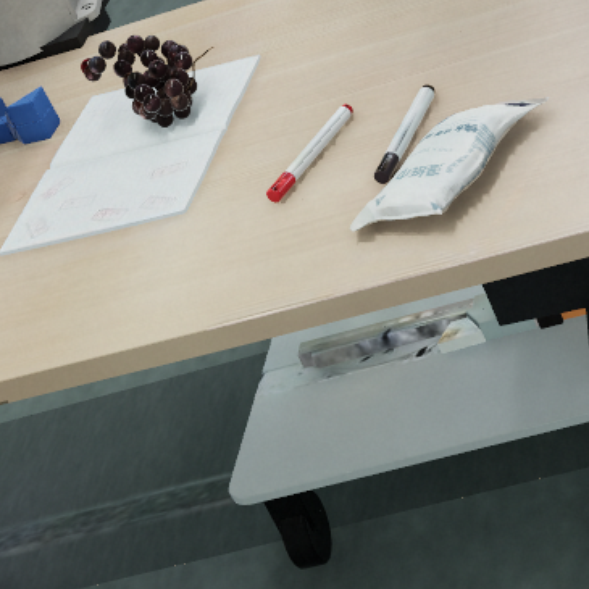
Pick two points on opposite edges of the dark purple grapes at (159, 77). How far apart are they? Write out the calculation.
Real span ≈ 9.3 cm
Edge pixels: (116, 62), (196, 90)
Span in the image = √((196 - 116)² + (90 - 62)²) = 85 px
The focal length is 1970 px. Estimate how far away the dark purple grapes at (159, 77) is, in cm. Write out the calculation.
Distance from the camera = focal length · real span / span in the image = 1970 · 9.3 / 85 = 215.5 cm
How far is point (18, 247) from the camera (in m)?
1.947
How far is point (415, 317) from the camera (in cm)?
258.5
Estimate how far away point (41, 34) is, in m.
2.334
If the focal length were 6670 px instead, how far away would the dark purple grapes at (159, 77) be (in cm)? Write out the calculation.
Distance from the camera = focal length · real span / span in the image = 6670 · 9.3 / 85 = 729.8 cm
